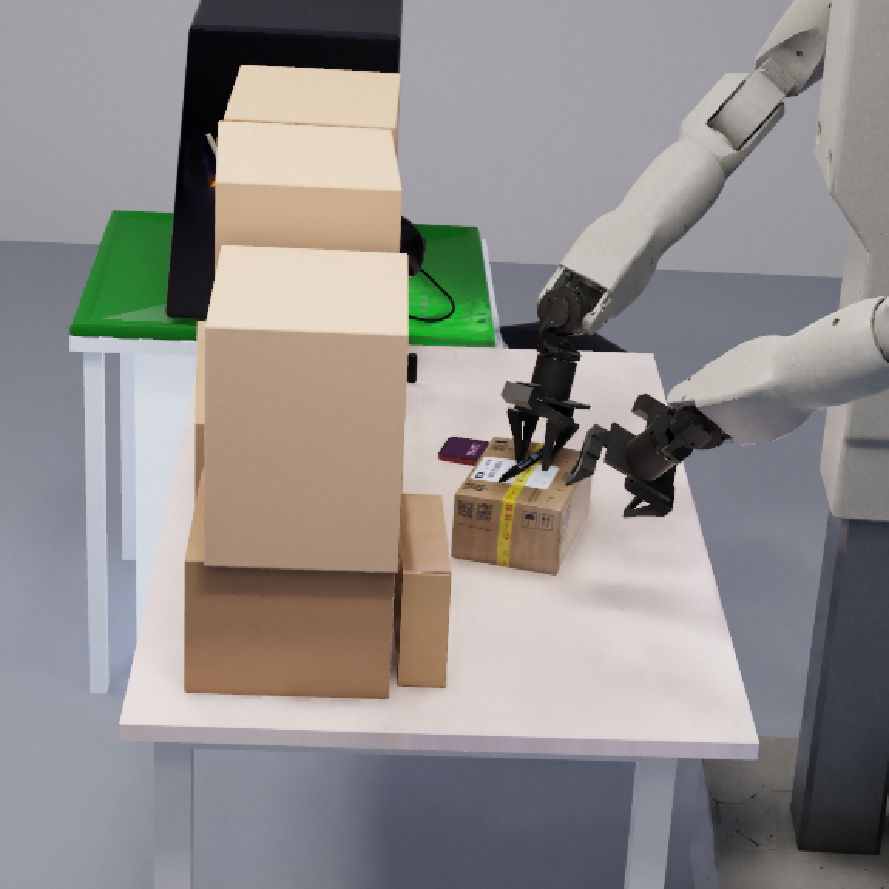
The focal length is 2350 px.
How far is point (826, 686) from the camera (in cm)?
332.6
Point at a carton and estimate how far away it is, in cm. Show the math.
Pixel: (286, 465)
Opposite edges: (299, 569), (310, 248)
Apparent size = sqrt((310 - 299)^2 + (569 - 248)^2) = 321 px
Real size: about 39.6 cm
Depth = focal length * real size / apparent size = 2350 * 39.6 / 321 = 289.9 cm
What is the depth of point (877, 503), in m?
3.18
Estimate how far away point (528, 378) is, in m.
3.81
